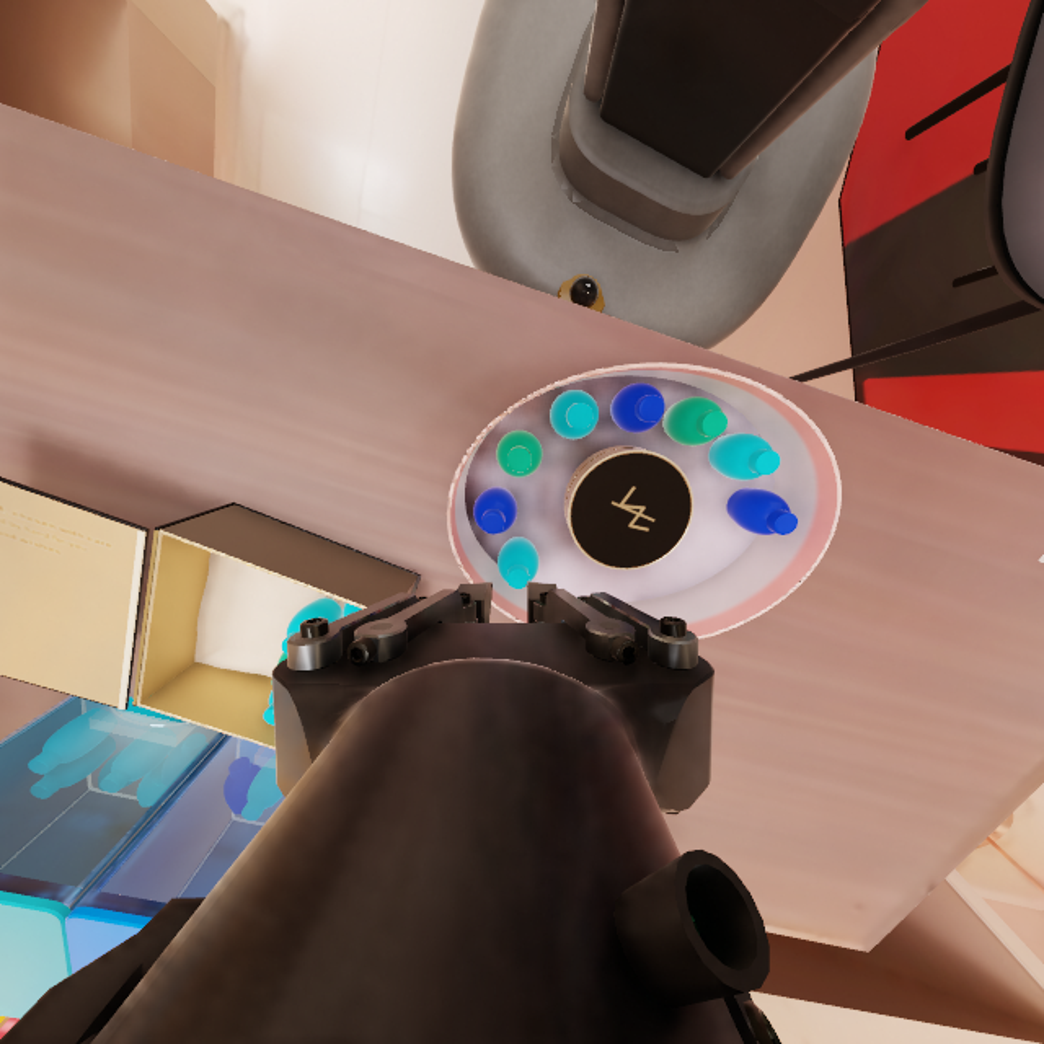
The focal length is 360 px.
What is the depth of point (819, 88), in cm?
29.0
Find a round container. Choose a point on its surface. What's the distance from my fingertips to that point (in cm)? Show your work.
Where the fingertips would meet: pixel (510, 589), depth ≈ 19.4 cm
Round container: pixel (637, 519), depth ≈ 21.2 cm
Forward = object depth − fingertip depth = 21.2 − 19.4 = 1.8 cm
Right of the fingertips ≈ 7.4 cm
Down from the fingertips ≈ -3.7 cm
Straight-line distance = √(forward² + right² + down²) = √(1.8² + 7.4² + (-3.7)²) = 8.5 cm
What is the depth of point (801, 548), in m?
0.21
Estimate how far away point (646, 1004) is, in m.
0.02
